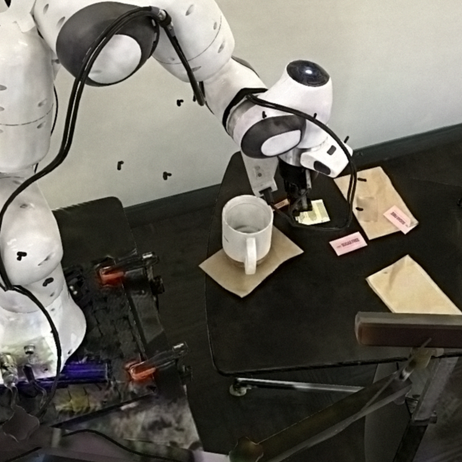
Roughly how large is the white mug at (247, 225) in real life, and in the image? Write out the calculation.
Actual span ≈ 14.2 cm
Opposite edges: (247, 195), (247, 274)
Span in the image = 274 - 195 = 79 px
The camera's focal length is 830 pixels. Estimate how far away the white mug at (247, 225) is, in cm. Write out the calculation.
Distance from the camera = focal length × actual span / span in the image = 830 × 14.2 / 79 = 149.2 cm
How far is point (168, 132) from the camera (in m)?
2.469
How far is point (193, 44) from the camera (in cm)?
105.6
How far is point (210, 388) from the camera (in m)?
2.422
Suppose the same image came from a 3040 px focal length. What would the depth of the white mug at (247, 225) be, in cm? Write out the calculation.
Distance from the camera = focal length × actual span / span in the image = 3040 × 14.2 / 79 = 546.4 cm
